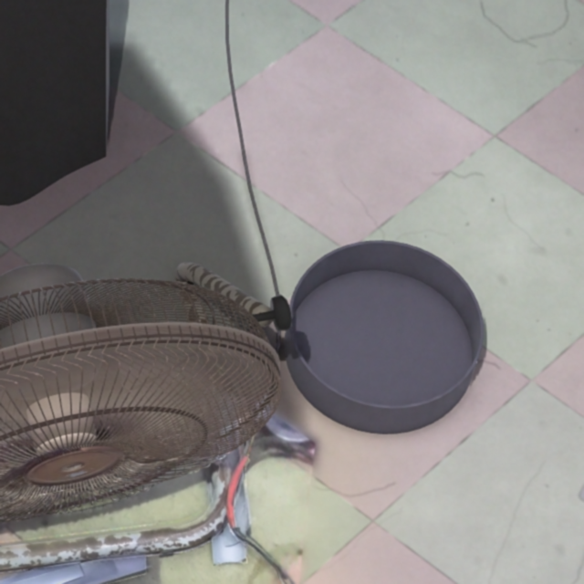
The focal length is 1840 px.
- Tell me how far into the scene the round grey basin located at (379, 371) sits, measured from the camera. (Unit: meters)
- 2.37 m
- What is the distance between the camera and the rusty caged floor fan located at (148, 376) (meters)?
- 1.80 m
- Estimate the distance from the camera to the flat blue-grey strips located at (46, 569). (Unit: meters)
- 2.18 m
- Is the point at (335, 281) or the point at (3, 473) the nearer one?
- The point at (3, 473)
